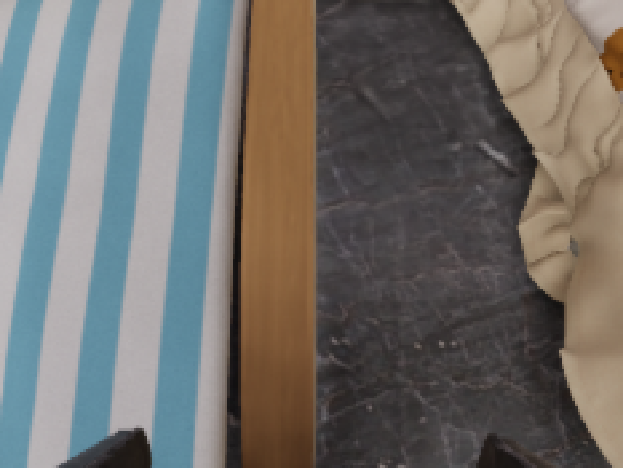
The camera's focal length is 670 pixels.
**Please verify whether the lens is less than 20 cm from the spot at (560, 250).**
no

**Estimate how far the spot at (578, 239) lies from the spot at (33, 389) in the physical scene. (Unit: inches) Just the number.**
11.8

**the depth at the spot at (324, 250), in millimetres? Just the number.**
394

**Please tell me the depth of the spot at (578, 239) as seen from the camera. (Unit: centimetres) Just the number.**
36.6

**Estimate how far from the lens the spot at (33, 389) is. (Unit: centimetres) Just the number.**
26.9

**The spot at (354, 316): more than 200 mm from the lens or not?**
yes

